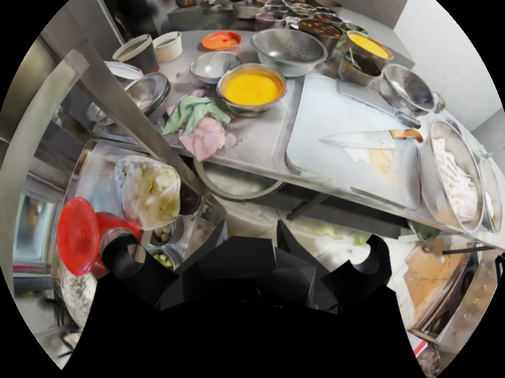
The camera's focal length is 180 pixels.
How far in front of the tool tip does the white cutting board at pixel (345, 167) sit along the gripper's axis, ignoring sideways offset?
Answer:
22.6 cm
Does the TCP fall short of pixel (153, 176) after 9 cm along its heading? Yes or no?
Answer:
yes
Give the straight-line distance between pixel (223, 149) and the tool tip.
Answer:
30.5 cm
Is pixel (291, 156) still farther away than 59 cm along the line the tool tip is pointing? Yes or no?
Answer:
no
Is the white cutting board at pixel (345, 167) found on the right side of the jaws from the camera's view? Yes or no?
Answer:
yes
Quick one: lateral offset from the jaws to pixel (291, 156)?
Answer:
8.3 cm to the right
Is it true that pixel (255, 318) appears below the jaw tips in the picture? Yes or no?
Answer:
yes
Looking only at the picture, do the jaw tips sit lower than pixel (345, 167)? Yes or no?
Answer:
yes
